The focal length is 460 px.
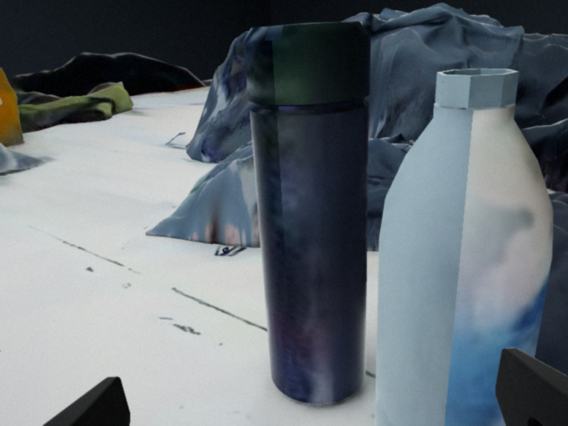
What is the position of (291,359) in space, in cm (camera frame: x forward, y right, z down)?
(28.2, 0.5, 8.9)

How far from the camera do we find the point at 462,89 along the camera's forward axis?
0.166 metres

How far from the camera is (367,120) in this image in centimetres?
24.4

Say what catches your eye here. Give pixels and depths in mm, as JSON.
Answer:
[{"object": "dark flask", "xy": [305, 157], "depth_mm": 231}]

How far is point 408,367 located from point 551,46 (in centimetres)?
73.0

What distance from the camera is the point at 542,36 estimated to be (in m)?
0.797

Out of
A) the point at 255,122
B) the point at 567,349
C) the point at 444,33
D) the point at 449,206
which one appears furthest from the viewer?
the point at 444,33

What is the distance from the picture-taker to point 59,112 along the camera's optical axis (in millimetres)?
1376

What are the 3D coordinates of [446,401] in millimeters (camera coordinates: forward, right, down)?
(190, 67, 77)

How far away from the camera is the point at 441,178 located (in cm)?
16.9

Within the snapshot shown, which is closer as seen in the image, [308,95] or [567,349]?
[308,95]

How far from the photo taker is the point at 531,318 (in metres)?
0.180

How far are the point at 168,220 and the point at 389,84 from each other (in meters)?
0.444

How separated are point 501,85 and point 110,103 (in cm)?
150.1

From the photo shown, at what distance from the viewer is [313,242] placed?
0.248 m

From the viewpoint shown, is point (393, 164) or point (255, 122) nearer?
point (255, 122)

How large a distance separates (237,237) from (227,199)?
1.72 inches

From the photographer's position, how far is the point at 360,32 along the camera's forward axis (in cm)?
22.1
